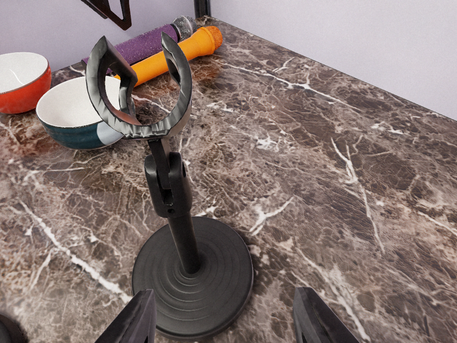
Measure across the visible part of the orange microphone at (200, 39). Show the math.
Physical size ≈ 4.9 cm
Endpoints: (195, 31), (209, 54)
Apparent size = √((209 - 195)² + (54 - 31)²) = 27 px
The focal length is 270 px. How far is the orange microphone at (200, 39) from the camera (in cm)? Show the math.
Depth = focal length × physical size / apparent size = 270 × 4.9 / 27 = 49.0 cm
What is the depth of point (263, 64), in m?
0.52
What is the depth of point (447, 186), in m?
0.33
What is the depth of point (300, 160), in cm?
36.2
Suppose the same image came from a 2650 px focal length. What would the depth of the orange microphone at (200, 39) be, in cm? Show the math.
Depth = focal length × physical size / apparent size = 2650 × 4.9 / 27 = 480.9 cm
